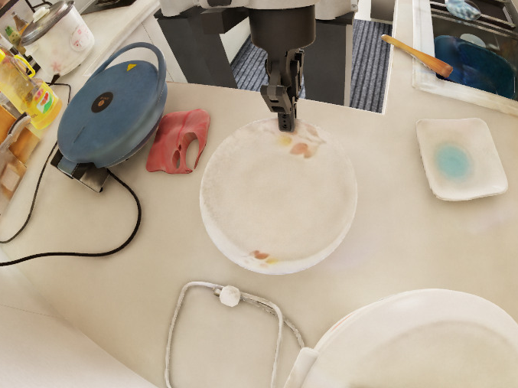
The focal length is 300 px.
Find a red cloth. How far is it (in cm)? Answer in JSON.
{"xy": [166, 147], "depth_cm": 56.2}
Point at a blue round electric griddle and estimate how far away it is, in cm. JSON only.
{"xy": [123, 103], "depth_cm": 55.8}
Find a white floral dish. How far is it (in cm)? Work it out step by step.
Location: (311, 190)
Endpoints: (199, 195), (357, 195)
Apparent size = 357 - 199 = 158 px
True size ~ 21.0 cm
Depth = focal length * true size / apparent size = 300 * 21.0 / 158 = 39.9 cm
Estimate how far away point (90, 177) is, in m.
0.52
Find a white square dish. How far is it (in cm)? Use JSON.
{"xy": [470, 174], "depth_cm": 44.1}
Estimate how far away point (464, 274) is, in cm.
36.6
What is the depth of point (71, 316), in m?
0.43
